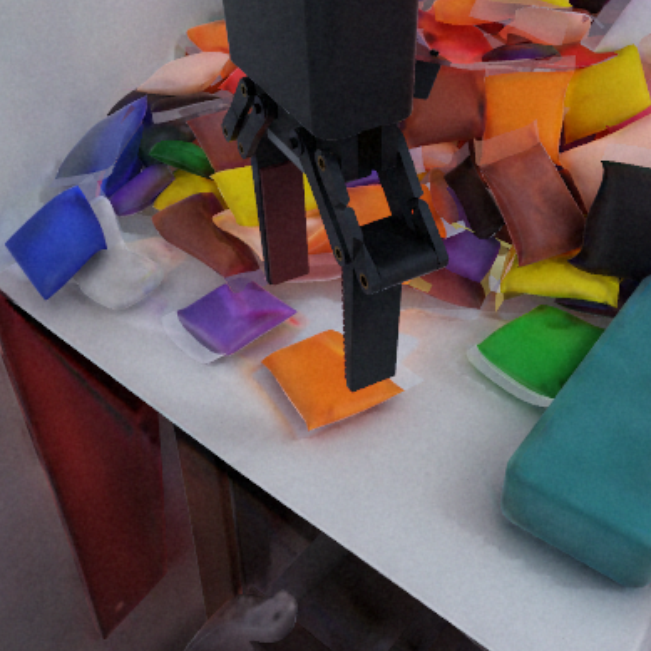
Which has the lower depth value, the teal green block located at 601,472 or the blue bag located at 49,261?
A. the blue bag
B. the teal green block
B.
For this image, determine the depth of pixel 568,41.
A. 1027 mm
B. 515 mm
B.
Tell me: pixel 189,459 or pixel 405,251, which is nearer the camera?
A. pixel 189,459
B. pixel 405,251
B.
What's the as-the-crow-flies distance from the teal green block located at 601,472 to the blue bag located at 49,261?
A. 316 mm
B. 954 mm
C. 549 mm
A.
